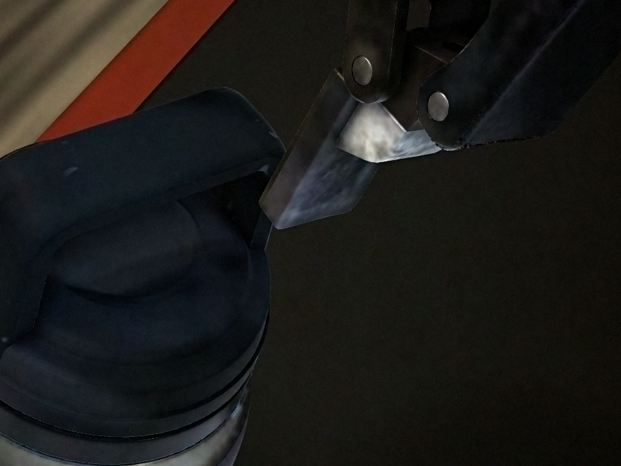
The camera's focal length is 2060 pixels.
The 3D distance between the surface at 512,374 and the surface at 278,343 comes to 21 cm.
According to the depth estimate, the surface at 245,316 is 46 cm from the camera.
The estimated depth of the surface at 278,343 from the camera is 171 cm.
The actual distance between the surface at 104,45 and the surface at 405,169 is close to 30 cm.
